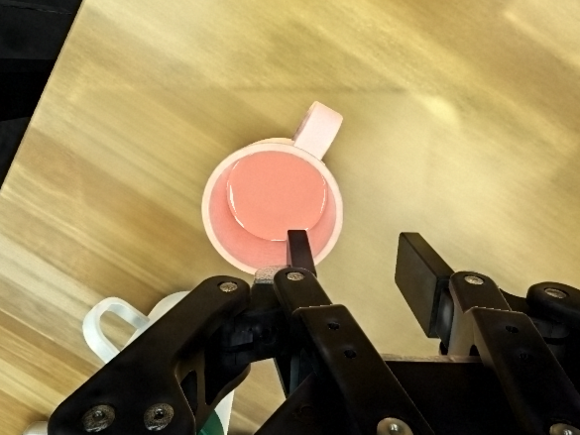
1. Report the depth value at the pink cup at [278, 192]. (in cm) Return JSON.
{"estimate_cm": 21.7}
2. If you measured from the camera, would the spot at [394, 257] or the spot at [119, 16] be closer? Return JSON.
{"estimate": "spot at [119, 16]"}
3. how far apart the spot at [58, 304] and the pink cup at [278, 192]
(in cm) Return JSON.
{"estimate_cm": 18.5}
